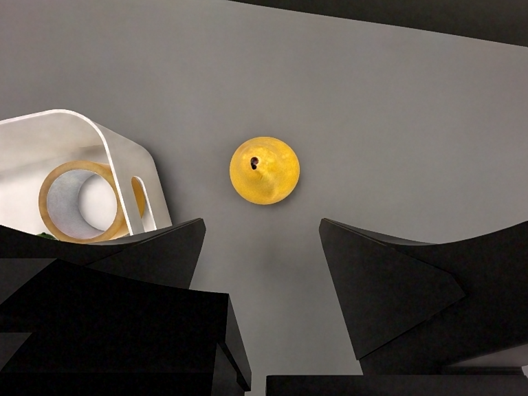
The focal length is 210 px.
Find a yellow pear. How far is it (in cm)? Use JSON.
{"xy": [257, 159], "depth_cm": 17.8}
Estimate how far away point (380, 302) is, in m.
0.070
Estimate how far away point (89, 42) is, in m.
0.259
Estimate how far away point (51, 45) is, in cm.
25.9
